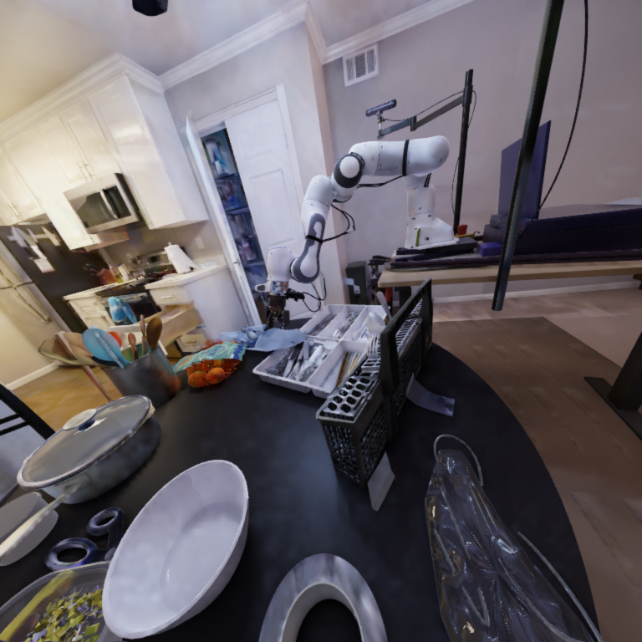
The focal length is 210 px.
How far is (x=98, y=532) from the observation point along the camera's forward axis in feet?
1.12

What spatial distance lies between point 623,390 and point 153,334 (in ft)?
6.61

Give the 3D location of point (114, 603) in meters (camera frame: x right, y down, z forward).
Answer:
(-0.223, 0.304, 0.226)

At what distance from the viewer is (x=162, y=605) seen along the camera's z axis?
255 millimetres

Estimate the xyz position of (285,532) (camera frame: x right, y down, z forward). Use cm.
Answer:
(-5.2, 31.0, 30.7)

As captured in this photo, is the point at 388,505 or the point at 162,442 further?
the point at 162,442

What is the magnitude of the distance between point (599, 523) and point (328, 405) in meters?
1.19

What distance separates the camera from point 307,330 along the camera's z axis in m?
0.83

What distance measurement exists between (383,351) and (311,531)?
280 millimetres

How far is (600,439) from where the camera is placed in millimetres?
967

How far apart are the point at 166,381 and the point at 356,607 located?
0.65m

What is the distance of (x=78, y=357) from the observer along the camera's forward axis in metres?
0.52

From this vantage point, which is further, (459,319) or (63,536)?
(459,319)

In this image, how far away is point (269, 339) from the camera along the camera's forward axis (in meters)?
0.73

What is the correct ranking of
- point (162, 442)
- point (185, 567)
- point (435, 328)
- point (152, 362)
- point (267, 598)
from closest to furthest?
point (267, 598)
point (185, 567)
point (162, 442)
point (152, 362)
point (435, 328)

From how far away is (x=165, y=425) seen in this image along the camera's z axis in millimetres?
539

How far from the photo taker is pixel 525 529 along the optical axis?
0.879 ft
